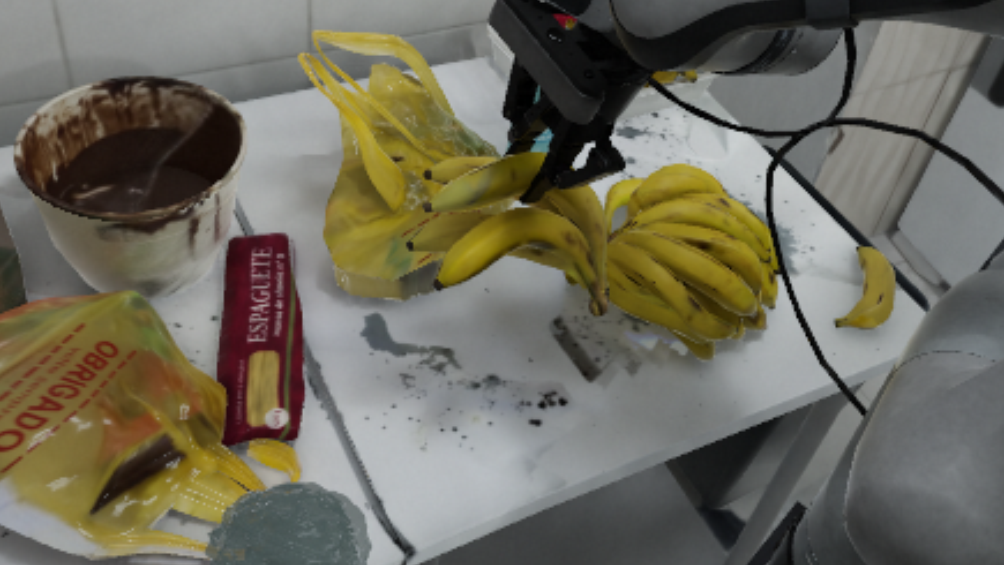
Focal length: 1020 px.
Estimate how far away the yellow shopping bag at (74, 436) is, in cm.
88.7
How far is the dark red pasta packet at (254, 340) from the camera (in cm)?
98.4
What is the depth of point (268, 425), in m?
0.947
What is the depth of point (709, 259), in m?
1.053
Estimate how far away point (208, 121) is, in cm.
109.0
